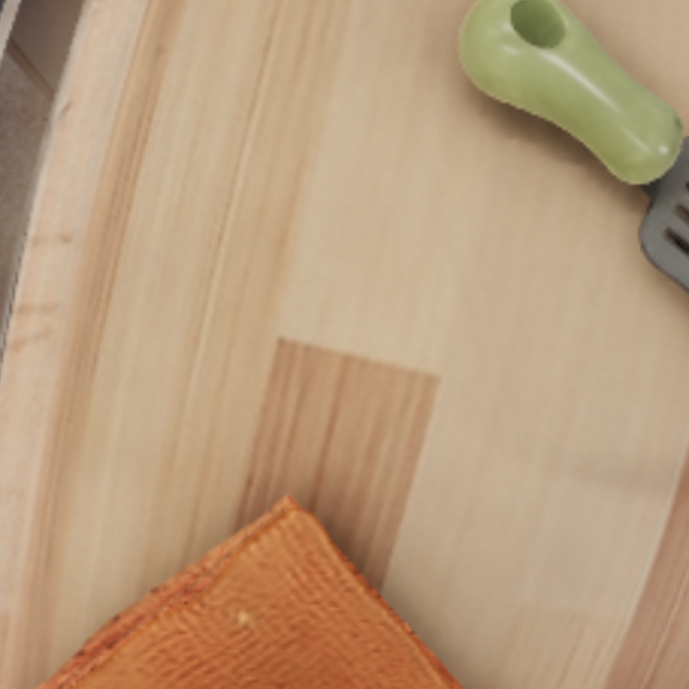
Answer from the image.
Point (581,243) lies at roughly 0.129m from the camera.
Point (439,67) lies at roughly 0.124m from the camera.
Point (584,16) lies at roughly 0.129m from the camera.
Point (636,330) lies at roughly 0.131m from the camera.
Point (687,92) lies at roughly 0.133m from the camera.
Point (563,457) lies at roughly 0.129m from the camera.
